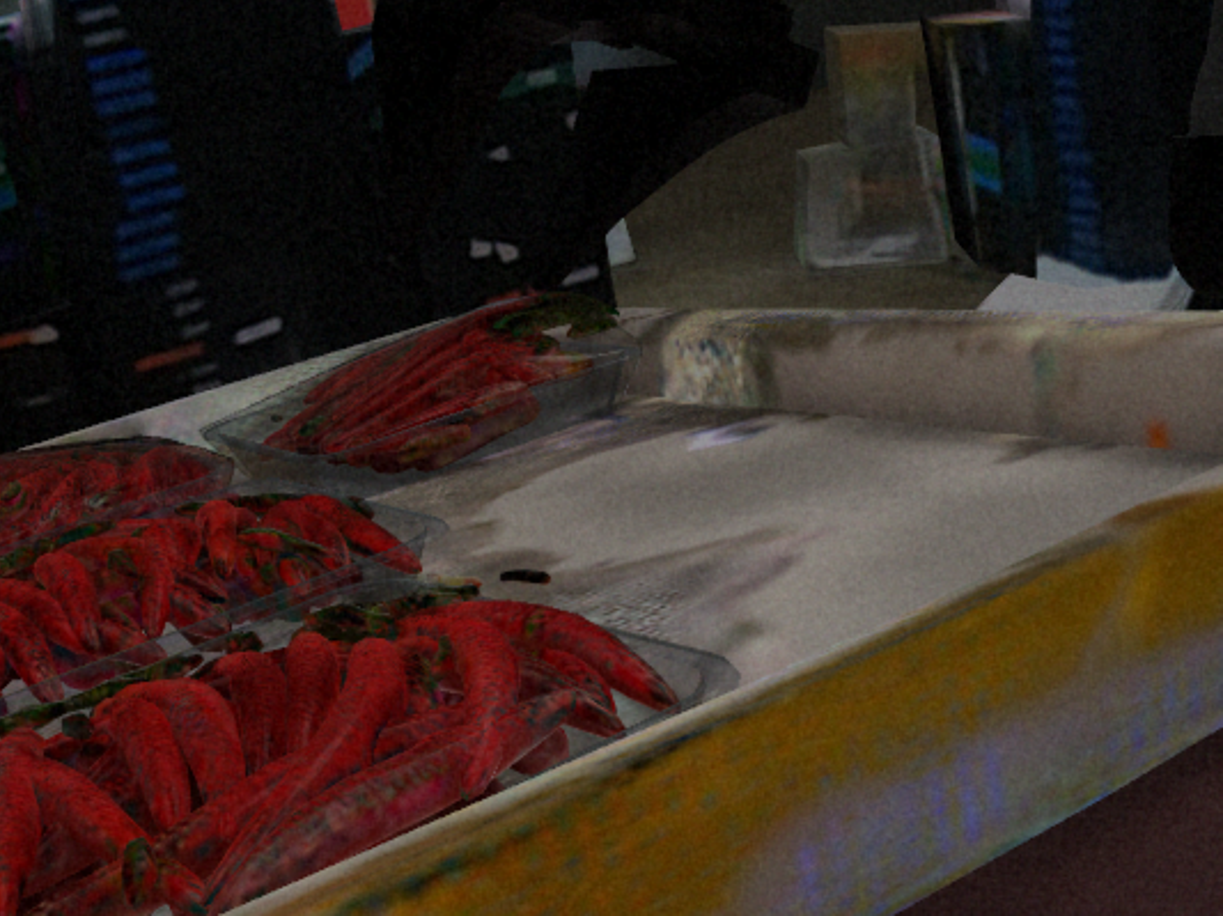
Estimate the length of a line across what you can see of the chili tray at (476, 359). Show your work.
Real size ≈ 13.4 cm
Edge pixels: (238, 469), (625, 332)
Size in the image = sqrt((625 - 238)^2 + (469 - 332)^2) = 411 px
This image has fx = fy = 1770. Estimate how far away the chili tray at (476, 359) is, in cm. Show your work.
Distance = focal length * real size / size in the image = 1770 * 13.4 / 411 = 57.7 cm
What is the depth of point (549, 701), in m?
0.284
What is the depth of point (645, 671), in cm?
29.3
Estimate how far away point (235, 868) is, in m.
0.242
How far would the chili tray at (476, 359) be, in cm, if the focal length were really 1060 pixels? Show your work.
Distance = focal length * real size / size in the image = 1060 * 13.4 / 411 = 34.6 cm
